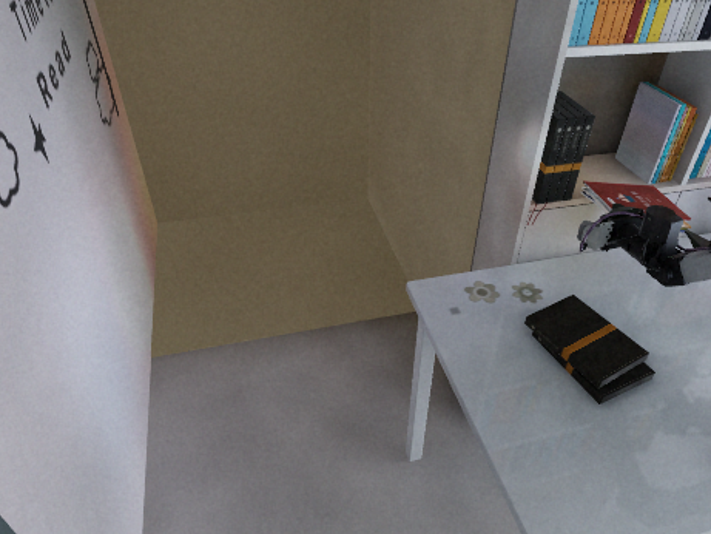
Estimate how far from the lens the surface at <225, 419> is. approx. 6.5 feet
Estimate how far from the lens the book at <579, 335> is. approx. 3.9 feet
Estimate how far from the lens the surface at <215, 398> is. approx. 6.8 feet
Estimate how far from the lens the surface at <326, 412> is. approx. 6.6 feet
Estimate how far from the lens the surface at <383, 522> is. approx. 5.5 feet
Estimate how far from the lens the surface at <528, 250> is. approx. 4.8 feet
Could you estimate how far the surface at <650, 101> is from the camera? approx. 4.6 feet
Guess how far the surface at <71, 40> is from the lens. approx. 6.0 feet
